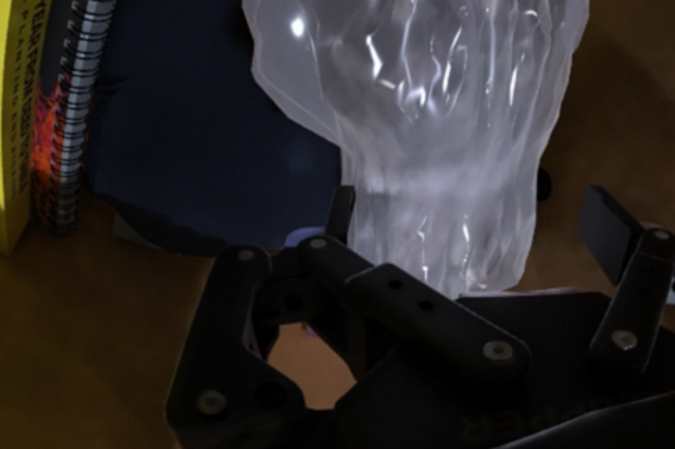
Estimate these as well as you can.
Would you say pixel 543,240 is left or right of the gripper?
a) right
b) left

a)

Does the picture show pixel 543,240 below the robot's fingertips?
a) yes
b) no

a)

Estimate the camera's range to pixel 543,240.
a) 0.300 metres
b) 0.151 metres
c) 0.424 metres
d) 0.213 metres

d)

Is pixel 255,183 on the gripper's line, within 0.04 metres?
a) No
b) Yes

a)

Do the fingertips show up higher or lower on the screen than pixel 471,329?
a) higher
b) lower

a)

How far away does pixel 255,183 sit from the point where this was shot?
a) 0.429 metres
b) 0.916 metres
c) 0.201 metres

c)

